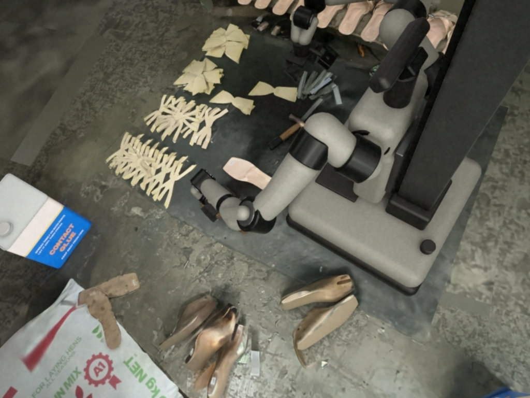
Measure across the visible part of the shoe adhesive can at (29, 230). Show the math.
Actual size ≈ 22.0 cm
Edges: (16, 253), (49, 196)
Size in pixels = √((49 − 16)² + (253 − 196)²) = 66 px
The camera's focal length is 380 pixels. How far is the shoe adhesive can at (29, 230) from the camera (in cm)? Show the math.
Distance = focal length × actual size / size in pixels = 380 × 22.0 / 66 = 126.7 cm
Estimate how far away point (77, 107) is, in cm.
181.5
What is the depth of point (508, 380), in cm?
111.0
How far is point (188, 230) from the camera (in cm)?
146.5
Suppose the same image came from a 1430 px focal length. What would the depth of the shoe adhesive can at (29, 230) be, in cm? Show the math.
Distance = focal length × actual size / size in pixels = 1430 × 22.0 / 66 = 476.7 cm
